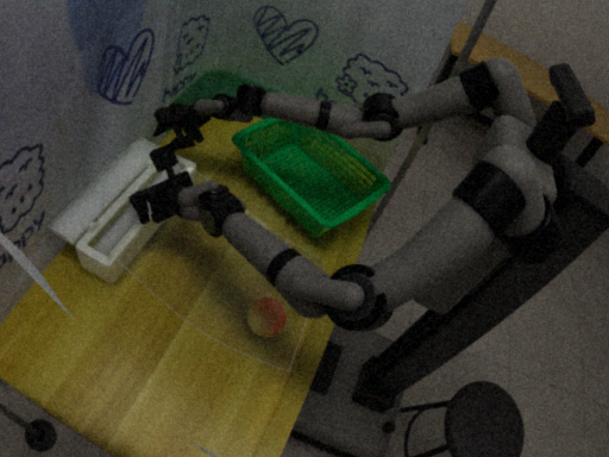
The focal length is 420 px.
The distance from the camera to the stool @ x=488, y=445 is one hundred eight centimetres.
The depth of pixel x=150, y=396 is sixty-eight centimetres.
Between the green plastic basket @ x=381, y=187 and the stool @ x=488, y=445, the distance is eighty-four centimetres.
From the lens, pixel x=312, y=430 is about one hundred twenty-six centimetres away.
Pixel x=539, y=238 and pixel x=312, y=430 sit about one hundred two centimetres from each other.
The green plastic basket @ x=381, y=187 has a depth from the camera of one hundred seven centimetres.
